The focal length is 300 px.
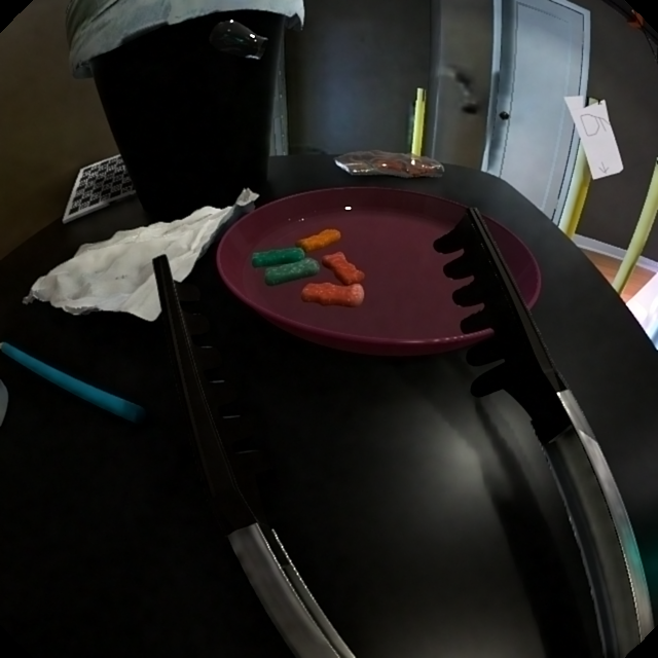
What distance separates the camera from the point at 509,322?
0.306 feet

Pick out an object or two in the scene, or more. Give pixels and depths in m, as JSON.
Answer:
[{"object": "green gummy candy", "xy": [296, 253], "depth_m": 0.174}, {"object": "crumpled white napkin", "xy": [128, 270], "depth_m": 0.175}, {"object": "clear plastic packet", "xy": [402, 161], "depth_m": 0.344}]

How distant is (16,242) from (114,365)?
20.24 inches

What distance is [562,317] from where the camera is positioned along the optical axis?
0.468 ft

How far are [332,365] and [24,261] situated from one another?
44.2cm

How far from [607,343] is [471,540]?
0.142 m

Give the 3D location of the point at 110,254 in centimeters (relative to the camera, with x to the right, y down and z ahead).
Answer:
(-16.6, -5.6, 18.5)

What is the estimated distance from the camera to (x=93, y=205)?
35.5 centimetres

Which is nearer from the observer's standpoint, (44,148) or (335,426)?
(335,426)

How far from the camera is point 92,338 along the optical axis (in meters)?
0.138

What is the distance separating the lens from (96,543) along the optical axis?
0.203 feet

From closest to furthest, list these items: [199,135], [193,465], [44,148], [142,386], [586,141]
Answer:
[193,465], [142,386], [199,135], [44,148], [586,141]

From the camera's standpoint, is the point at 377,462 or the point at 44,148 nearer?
the point at 377,462

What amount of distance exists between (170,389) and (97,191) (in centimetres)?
49.1

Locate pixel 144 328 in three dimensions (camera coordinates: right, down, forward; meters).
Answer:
(-0.099, 0.000, 0.143)

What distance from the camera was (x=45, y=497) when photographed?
0.226 feet

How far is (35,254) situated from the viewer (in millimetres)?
265

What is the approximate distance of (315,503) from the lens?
8.1 cm
